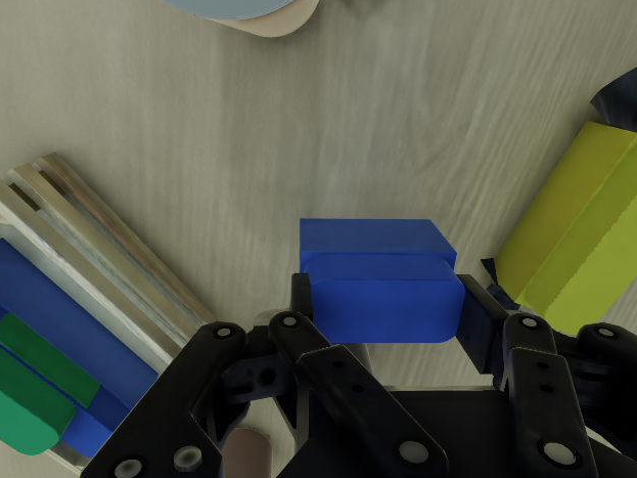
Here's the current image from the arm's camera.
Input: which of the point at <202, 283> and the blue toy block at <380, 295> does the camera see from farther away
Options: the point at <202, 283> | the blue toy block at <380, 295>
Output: the point at <202, 283>
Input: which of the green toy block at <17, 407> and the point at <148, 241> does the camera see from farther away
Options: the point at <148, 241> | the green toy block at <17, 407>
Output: the point at <148, 241>
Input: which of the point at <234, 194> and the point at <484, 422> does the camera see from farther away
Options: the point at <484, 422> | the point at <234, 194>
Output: the point at <234, 194>
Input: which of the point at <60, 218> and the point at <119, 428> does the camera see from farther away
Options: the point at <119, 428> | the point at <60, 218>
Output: the point at <60, 218>
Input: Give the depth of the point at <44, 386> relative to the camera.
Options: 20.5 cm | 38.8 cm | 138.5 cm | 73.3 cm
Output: 20.5 cm
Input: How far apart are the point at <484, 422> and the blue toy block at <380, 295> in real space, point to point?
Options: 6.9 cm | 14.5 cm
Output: 6.9 cm
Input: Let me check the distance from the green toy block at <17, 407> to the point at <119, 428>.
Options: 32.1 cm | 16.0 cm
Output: 16.0 cm
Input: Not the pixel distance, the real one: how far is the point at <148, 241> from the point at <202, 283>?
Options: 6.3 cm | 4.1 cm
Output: 4.1 cm
